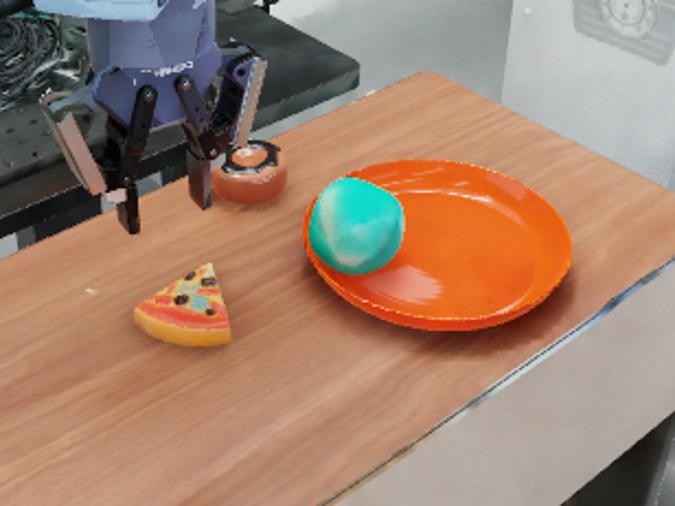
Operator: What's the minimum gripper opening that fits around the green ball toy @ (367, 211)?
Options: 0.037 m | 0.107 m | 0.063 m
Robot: 0.063 m
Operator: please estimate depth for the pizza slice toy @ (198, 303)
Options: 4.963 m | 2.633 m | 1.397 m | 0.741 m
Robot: 0.741 m
